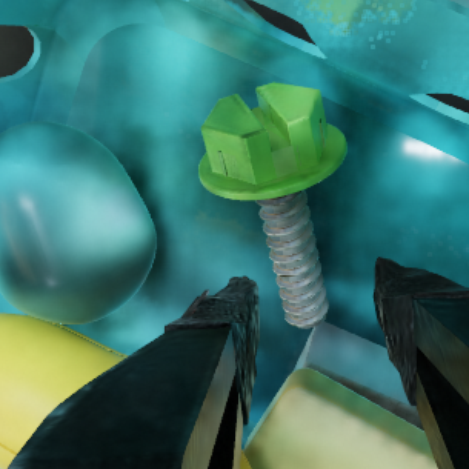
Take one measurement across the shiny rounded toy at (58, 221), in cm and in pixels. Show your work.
Real size ≈ 4.8 cm
Endpoints: (11, 127), (106, 316)
Size in the image = √((106 - 11)² + (316 - 127)²) = 212 px
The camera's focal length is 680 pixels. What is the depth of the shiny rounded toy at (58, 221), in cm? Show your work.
Distance = focal length × real size / size in the image = 680 × 4.8 / 212 = 15.4 cm
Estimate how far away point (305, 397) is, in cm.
15.2
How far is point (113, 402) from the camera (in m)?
0.09
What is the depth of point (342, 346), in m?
0.17
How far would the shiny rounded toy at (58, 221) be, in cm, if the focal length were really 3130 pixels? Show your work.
Distance = focal length × real size / size in the image = 3130 × 4.8 / 212 = 70.9 cm
